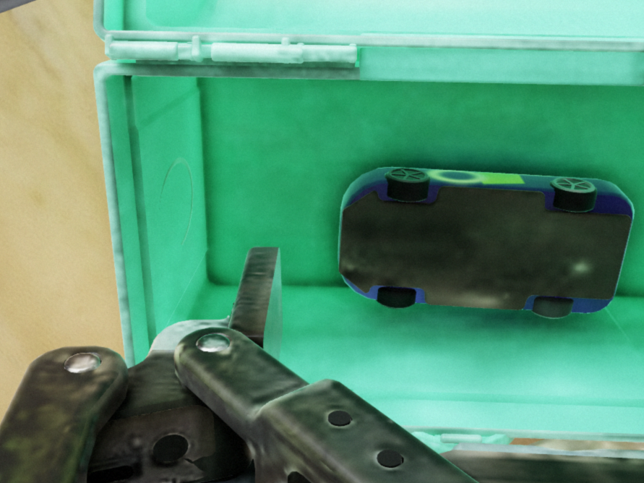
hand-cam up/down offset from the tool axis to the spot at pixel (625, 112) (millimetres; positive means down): -27
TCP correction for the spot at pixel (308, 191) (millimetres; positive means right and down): [-38, -5]
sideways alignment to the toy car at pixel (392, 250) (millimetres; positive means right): -17
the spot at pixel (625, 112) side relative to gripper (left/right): right
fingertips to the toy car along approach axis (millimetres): 12
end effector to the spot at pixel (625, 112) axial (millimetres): 34
